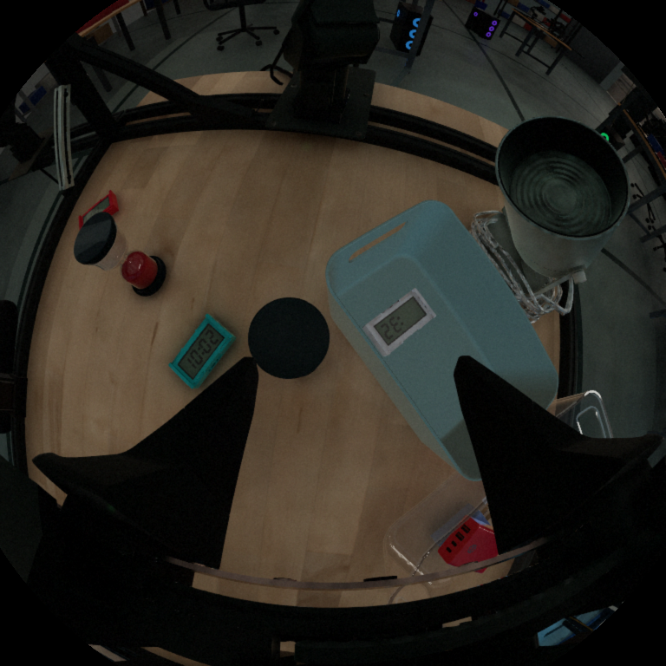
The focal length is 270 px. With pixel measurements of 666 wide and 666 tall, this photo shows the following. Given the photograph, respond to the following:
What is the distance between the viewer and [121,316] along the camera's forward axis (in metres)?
0.239

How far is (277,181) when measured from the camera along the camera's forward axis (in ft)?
0.908

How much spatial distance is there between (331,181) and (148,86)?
0.288 meters

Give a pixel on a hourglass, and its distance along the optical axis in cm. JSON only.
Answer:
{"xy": [101, 241], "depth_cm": 14.7}

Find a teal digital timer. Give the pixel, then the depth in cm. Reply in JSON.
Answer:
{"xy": [191, 357], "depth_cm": 22.7}

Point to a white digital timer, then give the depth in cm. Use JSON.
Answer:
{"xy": [408, 314], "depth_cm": 24.5}

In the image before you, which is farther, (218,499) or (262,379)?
(262,379)

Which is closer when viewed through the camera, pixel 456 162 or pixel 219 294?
pixel 219 294

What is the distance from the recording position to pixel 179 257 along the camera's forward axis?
0.254 meters

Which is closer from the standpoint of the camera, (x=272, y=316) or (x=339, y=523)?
(x=272, y=316)

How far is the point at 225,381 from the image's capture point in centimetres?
8.0

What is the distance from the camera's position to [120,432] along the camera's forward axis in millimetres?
219

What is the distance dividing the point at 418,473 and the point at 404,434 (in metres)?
0.045

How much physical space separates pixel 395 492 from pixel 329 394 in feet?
0.405

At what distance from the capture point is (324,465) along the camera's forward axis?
0.235 metres

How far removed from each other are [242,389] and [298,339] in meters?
0.069

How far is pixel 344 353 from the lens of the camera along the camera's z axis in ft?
0.831

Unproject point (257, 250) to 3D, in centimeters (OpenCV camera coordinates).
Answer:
(-7.6, -8.4, 26.2)

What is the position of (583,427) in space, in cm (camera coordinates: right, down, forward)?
(148.6, 56.4, 106.8)

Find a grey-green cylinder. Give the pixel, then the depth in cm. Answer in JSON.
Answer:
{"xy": [562, 161], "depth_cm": 14.2}

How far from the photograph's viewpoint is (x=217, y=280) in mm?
254
